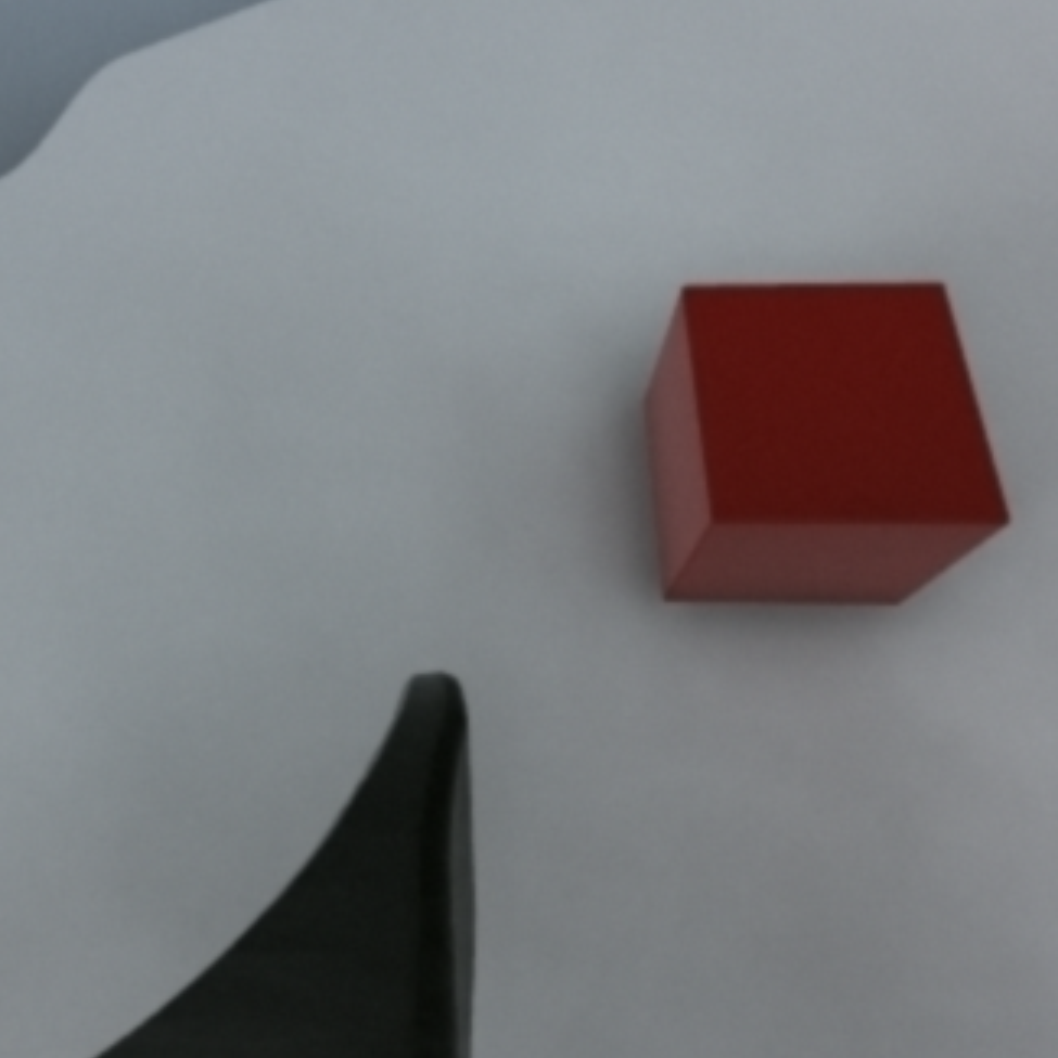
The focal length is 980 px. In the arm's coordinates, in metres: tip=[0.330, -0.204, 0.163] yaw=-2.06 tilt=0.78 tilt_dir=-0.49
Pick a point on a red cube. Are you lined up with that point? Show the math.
Red cube: at (838, 424)
Going straight down, the gripper lands at: (702, 801)
Gap right in the image ≈ 0.022 m
Gap up in the image ≈ 0.055 m
Image right, in the arm's axes = (cos(yaw), sin(yaw)) = (cos(-2.06), sin(-2.06)) = (-0.470, -0.883)
Image up, in the arm's axes = (-sin(yaw), cos(yaw)) = (0.883, -0.470)
Move = gap right · image right + gap up · image up = 0.022 · (-0.470, -0.883) + 0.055 · (0.883, -0.470) = (0.038, -0.045) m
Goal = tip + move = (0.330, -0.204) + (0.038, -0.045) = (0.368, -0.249) m
Distance to move = √(0.038² + (-0.045)²) = 0.059 m
Lined up (within 0.02 m)? 0.059 ≥ 0.02, so no
